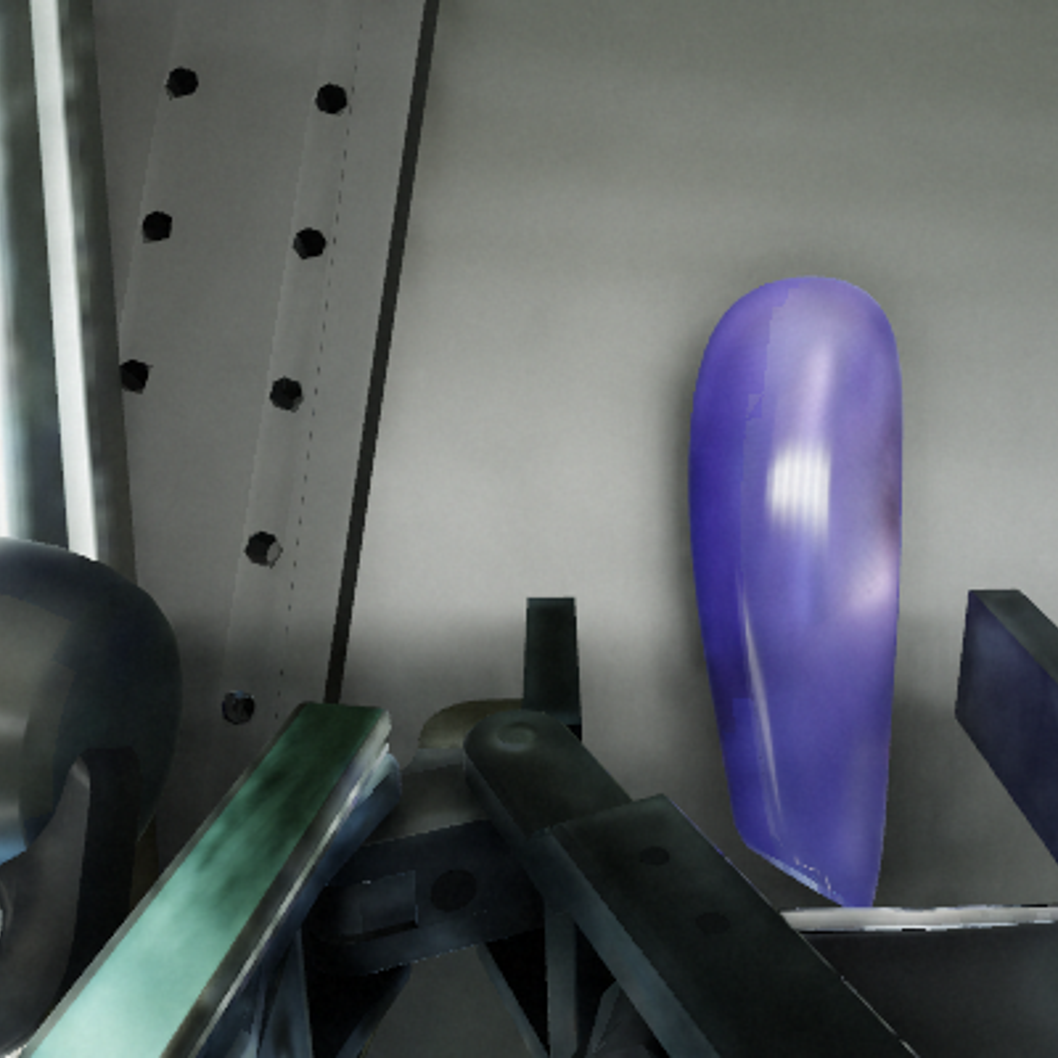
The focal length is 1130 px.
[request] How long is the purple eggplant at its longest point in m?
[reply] 0.089
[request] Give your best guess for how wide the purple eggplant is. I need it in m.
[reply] 0.030
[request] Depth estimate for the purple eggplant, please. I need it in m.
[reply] 0.166
